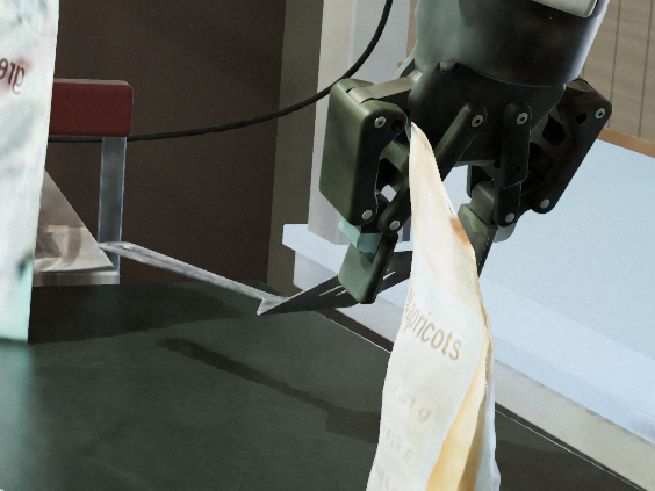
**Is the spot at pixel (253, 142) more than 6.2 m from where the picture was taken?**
no

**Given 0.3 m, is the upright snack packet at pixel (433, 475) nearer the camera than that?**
no

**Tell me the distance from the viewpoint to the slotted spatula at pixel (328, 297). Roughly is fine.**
approx. 1.2 m

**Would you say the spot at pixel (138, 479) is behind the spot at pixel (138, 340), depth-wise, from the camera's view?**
no

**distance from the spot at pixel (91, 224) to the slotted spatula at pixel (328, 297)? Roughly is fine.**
approx. 1.6 m

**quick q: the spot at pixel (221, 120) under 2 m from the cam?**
no

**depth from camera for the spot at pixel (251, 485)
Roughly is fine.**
approx. 1.1 m

